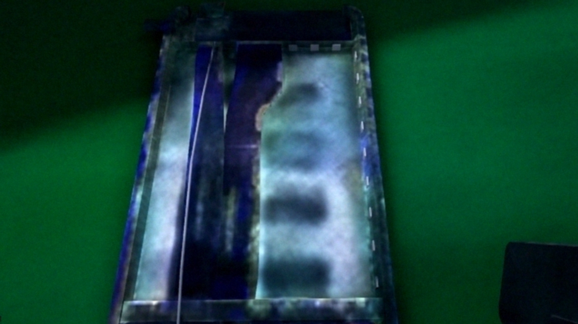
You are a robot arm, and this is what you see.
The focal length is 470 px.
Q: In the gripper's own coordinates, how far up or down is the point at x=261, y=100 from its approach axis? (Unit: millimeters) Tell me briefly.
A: Jog 23mm up.
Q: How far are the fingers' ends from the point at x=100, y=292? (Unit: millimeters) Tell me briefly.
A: The point at x=100, y=292 is 70mm away.
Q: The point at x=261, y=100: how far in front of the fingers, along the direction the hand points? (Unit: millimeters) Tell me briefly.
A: It's 88mm.
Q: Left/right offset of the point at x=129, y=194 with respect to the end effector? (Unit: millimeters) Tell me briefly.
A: 45mm left or so.
